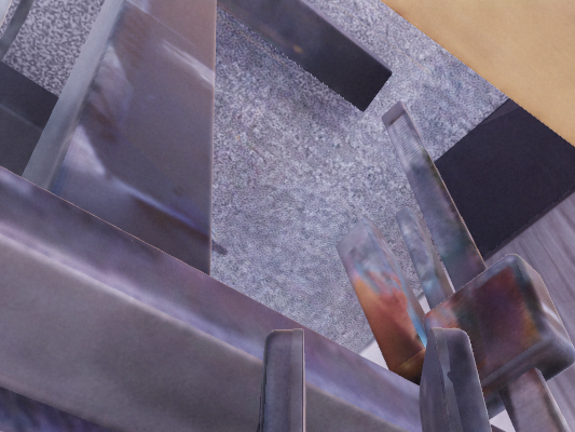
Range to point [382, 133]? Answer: Depth: 107.0 cm.
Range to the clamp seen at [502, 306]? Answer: Depth: 26.7 cm.
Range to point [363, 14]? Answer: Depth: 96.7 cm.
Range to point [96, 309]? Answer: Depth: 16.7 cm.
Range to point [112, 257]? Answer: Depth: 17.3 cm.
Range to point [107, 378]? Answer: Depth: 18.0 cm.
